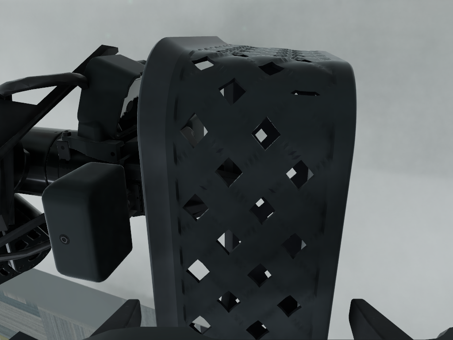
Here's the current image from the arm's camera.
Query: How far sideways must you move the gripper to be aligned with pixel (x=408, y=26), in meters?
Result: About 0.134 m right.
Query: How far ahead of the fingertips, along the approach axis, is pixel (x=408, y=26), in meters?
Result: 0.185 m from the fingertips.
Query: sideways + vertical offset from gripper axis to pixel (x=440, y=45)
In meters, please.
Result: The gripper should go 0.156 m right and 0.093 m up.
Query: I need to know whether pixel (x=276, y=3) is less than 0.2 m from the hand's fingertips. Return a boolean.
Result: false
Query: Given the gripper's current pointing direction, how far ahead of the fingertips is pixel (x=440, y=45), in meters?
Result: Approximately 0.175 m.
